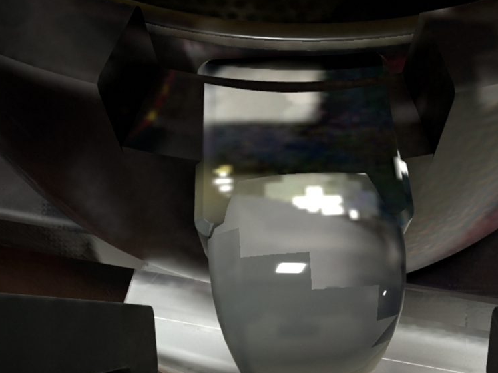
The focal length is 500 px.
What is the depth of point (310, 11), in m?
0.235
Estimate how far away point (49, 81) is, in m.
0.092
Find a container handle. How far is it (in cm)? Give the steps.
Location: (308, 258)
Edge pixels: (209, 266), (405, 267)
Size in pixels = √((405 - 209)² + (267 - 266)²) = 196 px
True size ≈ 3.7 cm
Depth = focal length · true size / size in pixels = 500 · 3.7 / 196 = 9.4 cm
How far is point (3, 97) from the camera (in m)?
0.104
